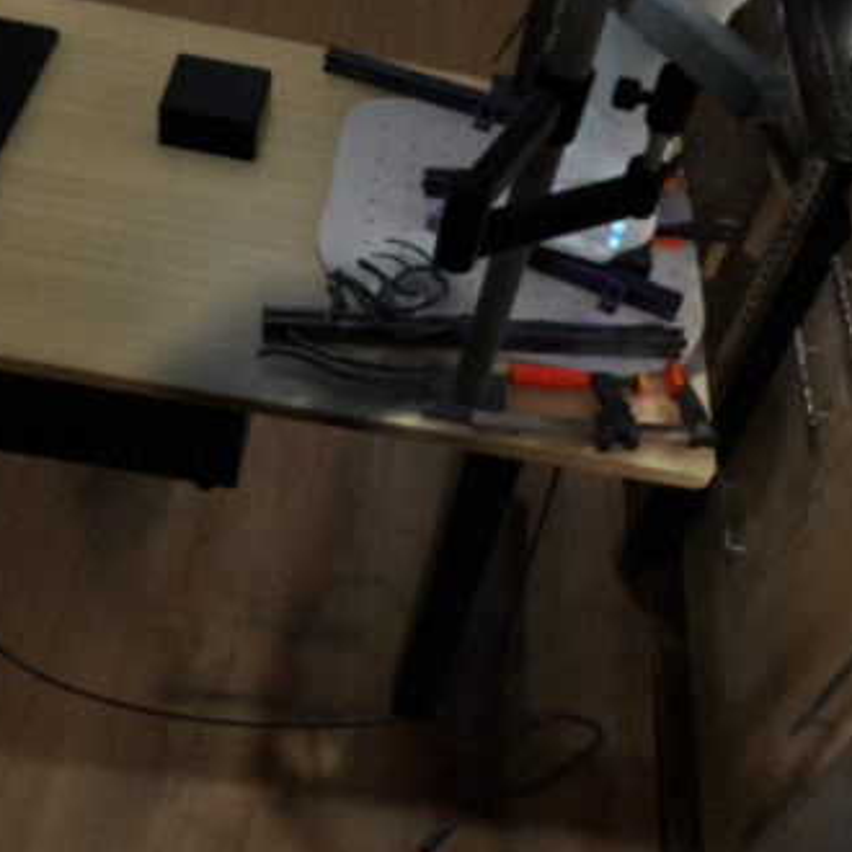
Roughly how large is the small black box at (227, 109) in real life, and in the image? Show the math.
Physical span ≈ 11.8 cm
Edges: (163, 97), (265, 116)
Span in pixels = sqrt((265 - 163)^2 + (116 - 97)^2) = 104 px
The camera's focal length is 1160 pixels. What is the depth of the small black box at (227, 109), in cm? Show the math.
Distance from the camera = focal length * physical span / span in pixels = 1160 * 11.8 / 104 = 131.6 cm
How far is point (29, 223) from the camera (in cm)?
125.1
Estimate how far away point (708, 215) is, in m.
1.909
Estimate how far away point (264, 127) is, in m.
1.433
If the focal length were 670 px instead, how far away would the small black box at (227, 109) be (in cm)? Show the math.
Distance from the camera = focal length * physical span / span in pixels = 670 * 11.8 / 104 = 76.0 cm
